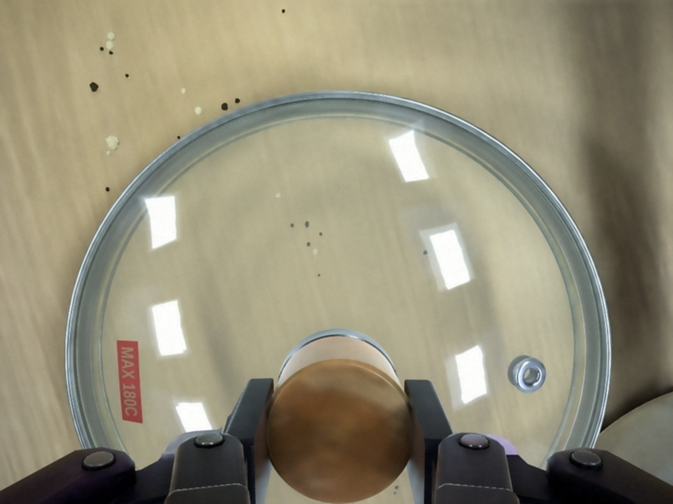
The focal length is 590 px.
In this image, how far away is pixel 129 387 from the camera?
17.6 cm

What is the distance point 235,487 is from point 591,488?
0.056 m

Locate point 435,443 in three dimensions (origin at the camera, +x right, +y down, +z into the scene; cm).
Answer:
(1.9, 3.8, 11.5)

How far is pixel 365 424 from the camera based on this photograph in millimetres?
135

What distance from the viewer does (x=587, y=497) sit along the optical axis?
0.306 feet

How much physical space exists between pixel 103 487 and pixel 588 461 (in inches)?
3.15

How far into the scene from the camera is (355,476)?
136 millimetres

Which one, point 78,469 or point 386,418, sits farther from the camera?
point 386,418

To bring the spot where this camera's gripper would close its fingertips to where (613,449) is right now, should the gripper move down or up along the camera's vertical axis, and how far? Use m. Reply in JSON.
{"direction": "down", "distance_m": 0.028}

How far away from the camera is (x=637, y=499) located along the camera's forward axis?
0.089 meters

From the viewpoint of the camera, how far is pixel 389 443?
5.34 inches

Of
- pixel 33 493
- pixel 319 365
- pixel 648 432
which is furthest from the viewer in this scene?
pixel 648 432

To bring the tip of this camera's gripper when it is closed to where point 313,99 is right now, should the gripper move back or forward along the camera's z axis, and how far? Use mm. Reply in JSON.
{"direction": "forward", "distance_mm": 23}

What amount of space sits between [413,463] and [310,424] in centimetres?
2.5

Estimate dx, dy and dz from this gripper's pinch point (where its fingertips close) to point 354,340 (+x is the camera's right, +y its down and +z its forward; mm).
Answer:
(4, -19, 1)

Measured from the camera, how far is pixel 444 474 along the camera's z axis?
96mm

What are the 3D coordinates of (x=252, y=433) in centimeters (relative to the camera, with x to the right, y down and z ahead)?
(-1.7, 3.6, 11.7)

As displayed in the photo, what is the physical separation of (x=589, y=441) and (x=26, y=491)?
6.30 inches

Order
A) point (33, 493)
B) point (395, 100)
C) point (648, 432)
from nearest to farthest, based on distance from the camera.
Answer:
point (33, 493) → point (395, 100) → point (648, 432)

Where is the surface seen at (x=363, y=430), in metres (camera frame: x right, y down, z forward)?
(0.006, 0.041, 0.135)

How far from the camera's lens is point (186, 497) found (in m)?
0.082

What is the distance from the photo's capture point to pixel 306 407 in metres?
0.134

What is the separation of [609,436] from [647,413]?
16 millimetres

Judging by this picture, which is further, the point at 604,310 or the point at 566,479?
the point at 604,310

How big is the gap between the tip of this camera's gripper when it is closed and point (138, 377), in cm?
6.3

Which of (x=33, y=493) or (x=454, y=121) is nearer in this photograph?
(x=33, y=493)
